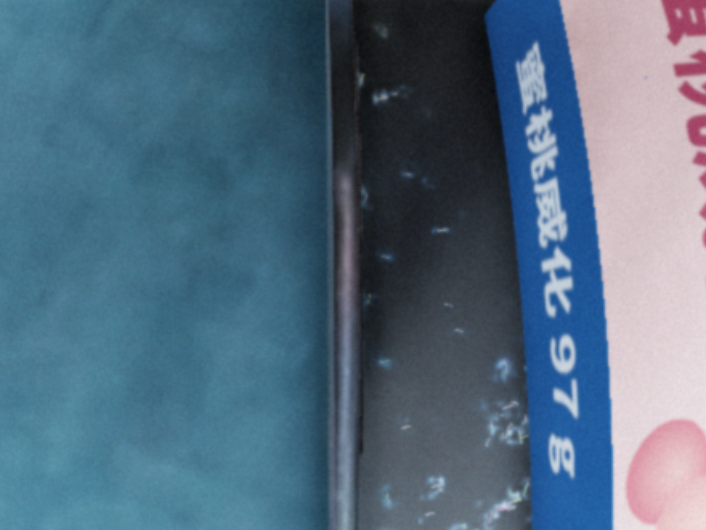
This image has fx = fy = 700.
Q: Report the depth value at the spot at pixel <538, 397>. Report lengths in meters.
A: roughly 0.180 m
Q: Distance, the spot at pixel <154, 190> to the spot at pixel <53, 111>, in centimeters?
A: roughly 3.8 cm
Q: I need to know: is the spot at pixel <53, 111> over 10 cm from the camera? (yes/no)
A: yes
